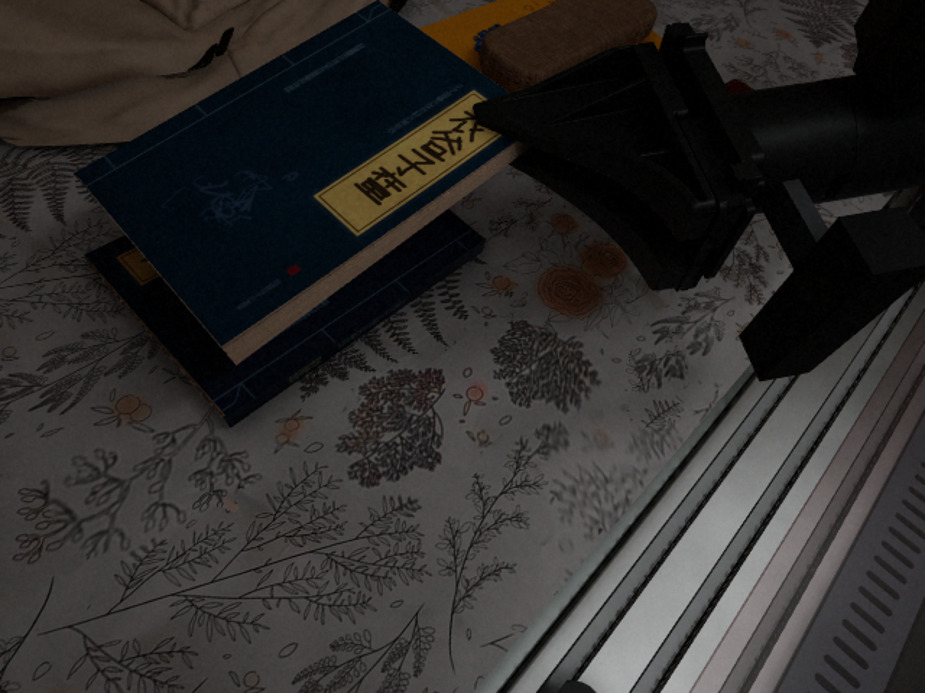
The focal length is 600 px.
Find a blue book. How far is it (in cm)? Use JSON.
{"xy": [257, 210], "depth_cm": 26.7}
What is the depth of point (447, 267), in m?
0.359
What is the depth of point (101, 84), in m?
0.386
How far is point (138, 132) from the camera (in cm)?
38.7
